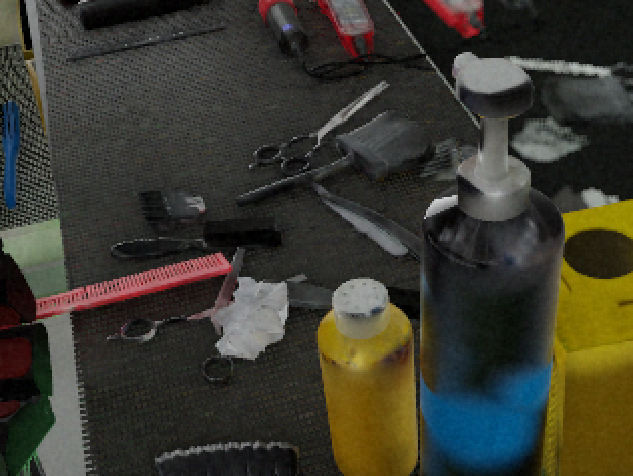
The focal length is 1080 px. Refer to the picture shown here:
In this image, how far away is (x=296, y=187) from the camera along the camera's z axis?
0.94m

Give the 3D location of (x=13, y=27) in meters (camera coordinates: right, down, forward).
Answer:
(-0.427, -0.297, 1.525)

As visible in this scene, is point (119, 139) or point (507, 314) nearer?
point (507, 314)

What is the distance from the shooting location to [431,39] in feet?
3.60

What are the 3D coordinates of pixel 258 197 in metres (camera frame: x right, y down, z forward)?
(-0.050, -0.035, 0.933)

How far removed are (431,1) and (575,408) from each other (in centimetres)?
56.4

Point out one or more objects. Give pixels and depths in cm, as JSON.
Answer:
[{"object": "silver scissors", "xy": [238, 264], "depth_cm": 87.5}, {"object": "red comb", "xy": [155, 286], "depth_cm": 82.9}, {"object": "tall black pump bottle", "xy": [513, 320], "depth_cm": 53.6}, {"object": "grey wide brush", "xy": [374, 139], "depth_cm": 96.1}, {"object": "yellow bottle", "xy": [360, 408], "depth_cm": 64.0}]

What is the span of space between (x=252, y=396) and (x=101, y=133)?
0.40 m

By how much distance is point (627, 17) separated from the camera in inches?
27.18

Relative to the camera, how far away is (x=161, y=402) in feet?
2.52

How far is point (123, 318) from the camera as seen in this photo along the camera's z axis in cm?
84.3

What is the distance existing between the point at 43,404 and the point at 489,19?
48.5cm

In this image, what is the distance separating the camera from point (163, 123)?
1.06 metres

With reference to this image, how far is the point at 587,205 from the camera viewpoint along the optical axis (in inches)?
32.06

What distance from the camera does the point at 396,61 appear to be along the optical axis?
1.11 meters

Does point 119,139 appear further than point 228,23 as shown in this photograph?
No

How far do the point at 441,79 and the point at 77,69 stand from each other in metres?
0.39

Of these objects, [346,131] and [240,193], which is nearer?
[240,193]
